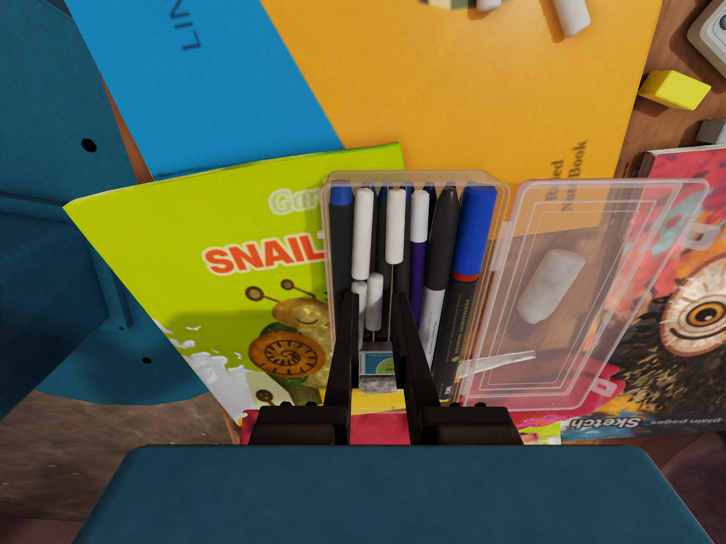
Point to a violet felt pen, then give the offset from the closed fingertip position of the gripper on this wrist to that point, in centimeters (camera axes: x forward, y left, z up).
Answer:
(421,239), offset (-1.3, -2.2, 3.6)

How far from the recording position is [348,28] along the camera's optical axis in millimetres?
131

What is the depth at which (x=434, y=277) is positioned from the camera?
16.0 centimetres

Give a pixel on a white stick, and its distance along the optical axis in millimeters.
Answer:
[361, 271], 155 millimeters

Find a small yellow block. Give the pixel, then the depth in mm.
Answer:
[674,85], 137 mm

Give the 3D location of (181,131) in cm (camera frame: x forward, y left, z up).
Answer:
(15.1, 8.8, 6.8)

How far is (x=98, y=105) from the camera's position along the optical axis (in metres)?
0.29

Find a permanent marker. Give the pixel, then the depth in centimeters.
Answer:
[478, 202], 13.6 centimeters

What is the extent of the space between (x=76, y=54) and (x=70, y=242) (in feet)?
0.58

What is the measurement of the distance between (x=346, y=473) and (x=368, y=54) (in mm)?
155

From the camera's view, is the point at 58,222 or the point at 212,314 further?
the point at 58,222

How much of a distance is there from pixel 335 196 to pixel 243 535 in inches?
4.55

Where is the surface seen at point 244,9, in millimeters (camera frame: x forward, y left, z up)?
(127, 48, 107)

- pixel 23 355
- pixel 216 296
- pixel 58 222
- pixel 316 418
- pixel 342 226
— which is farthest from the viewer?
pixel 58 222

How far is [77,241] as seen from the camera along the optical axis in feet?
1.10

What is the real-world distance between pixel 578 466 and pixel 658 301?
0.19m

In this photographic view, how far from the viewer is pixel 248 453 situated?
0.263 ft

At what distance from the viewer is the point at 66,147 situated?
306mm

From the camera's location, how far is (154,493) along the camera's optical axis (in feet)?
0.24

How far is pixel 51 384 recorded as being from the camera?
49.6 centimetres

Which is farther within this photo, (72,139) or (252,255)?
(72,139)
